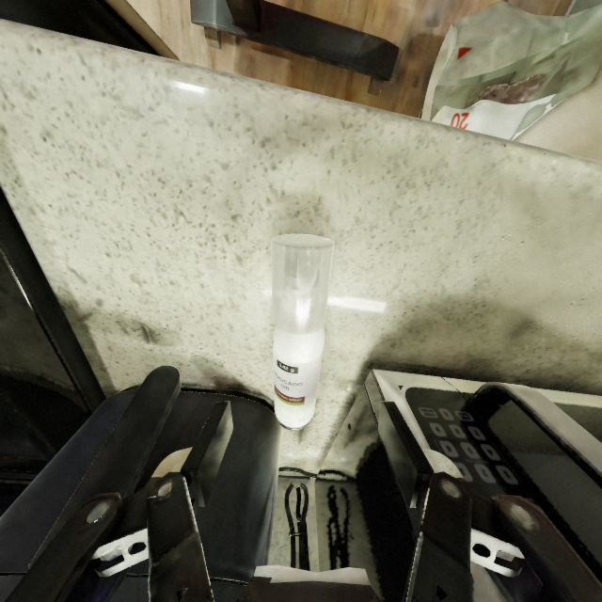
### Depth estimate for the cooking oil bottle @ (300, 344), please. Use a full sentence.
The estimated depth of the cooking oil bottle @ (300, 344) from the camera is 0.176 metres.

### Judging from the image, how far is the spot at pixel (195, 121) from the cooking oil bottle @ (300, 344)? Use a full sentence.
The distance separating the spot at pixel (195, 121) and the cooking oil bottle @ (300, 344) is roughly 0.188 metres.

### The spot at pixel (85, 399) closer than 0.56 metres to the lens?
Yes.

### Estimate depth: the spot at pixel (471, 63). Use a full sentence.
Seen from the camera, the spot at pixel (471, 63) lies at a depth of 0.534 metres.

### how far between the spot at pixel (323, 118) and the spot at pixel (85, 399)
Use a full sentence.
As the crow flies, the spot at pixel (323, 118) to the spot at pixel (85, 399) is 0.423 metres.

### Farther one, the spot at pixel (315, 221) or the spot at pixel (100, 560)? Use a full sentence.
Measured from the camera, the farther of the spot at pixel (315, 221) and the spot at pixel (100, 560) is the spot at pixel (315, 221).

